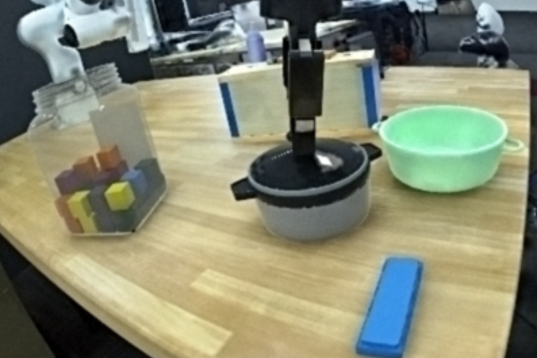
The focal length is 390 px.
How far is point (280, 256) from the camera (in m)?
0.361
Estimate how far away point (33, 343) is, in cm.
71.6
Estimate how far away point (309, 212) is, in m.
0.352
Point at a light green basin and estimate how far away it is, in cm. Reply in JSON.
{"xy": [442, 160], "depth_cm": 38.4}
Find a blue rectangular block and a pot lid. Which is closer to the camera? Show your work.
Blue rectangular block: at (380, 323), depth ≈ 25.1 cm
Pot lid: at (341, 158), depth ≈ 37.4 cm
Depths: 25.1 < 37.4
Closer: blue rectangular block
